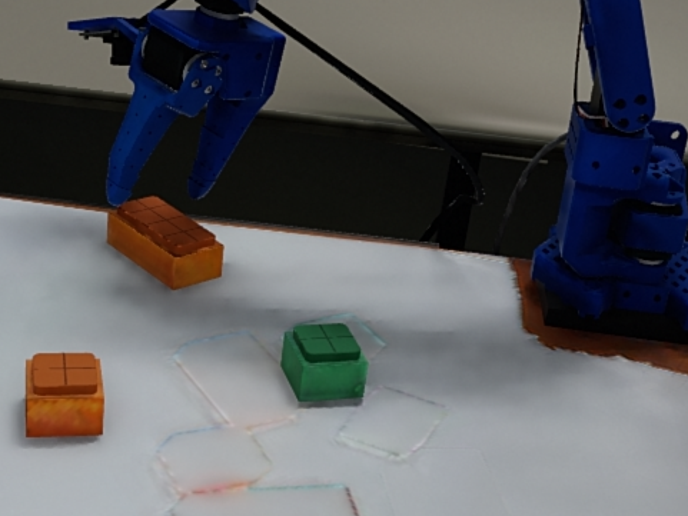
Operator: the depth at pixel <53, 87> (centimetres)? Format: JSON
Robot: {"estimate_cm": 100.0}
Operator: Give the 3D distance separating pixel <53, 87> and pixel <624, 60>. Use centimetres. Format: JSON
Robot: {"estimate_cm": 54.5}
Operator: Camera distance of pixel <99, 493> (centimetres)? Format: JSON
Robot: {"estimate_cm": 50.0}
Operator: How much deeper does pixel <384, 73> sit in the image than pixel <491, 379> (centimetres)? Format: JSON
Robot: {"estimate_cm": 51.2}
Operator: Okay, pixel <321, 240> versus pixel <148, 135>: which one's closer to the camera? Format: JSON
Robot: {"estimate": "pixel <148, 135>"}
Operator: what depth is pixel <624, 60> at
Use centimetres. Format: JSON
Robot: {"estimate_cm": 59.5}
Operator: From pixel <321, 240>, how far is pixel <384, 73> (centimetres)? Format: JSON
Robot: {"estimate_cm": 42.8}
